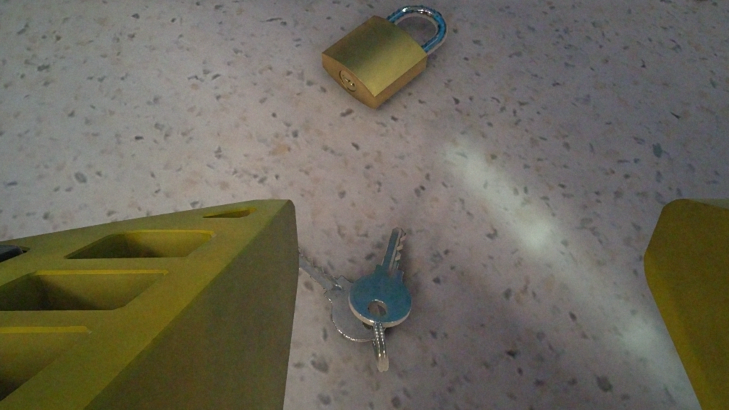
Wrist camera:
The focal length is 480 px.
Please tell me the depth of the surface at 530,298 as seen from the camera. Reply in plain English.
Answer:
I'd say 12.7 centimeters.
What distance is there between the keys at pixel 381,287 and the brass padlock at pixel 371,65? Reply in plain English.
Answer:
About 7.0 centimeters.
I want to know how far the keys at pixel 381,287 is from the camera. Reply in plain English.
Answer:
Roughly 11.6 centimeters from the viewpoint.
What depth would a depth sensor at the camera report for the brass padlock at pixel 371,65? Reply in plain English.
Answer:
That's 14.6 centimeters.
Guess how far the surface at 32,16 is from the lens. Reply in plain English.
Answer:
Looks like 16.9 centimeters.
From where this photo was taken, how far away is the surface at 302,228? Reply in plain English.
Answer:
Its depth is about 13.5 centimeters.
